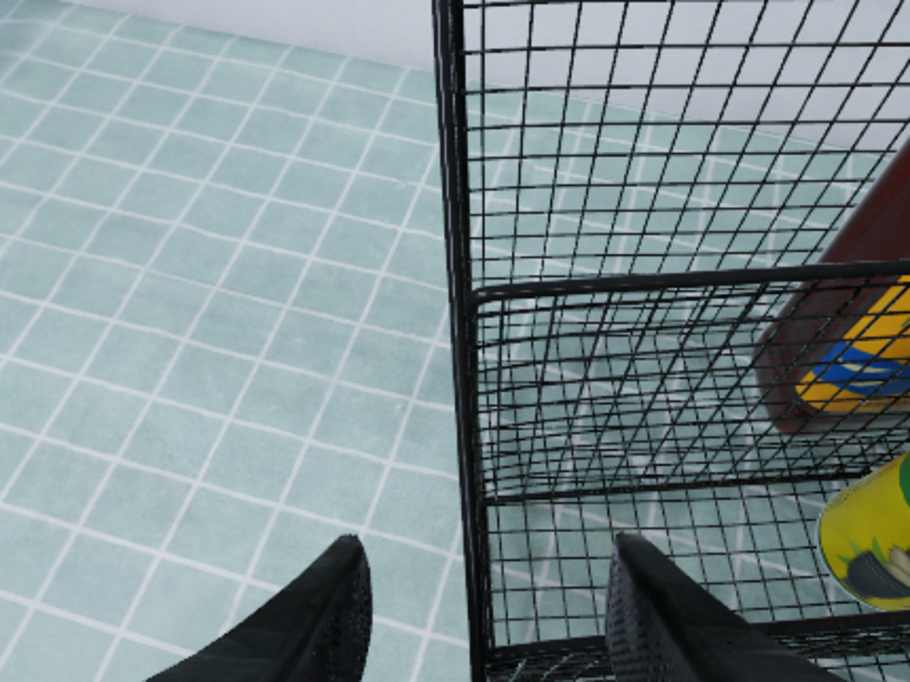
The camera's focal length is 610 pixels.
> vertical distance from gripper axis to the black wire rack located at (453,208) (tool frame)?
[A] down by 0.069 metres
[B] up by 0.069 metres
B
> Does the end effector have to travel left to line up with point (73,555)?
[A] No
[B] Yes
B
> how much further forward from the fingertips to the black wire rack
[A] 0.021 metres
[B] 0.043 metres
B
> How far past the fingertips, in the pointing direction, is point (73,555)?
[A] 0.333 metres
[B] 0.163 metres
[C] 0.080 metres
B
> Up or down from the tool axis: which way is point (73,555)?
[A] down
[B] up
A
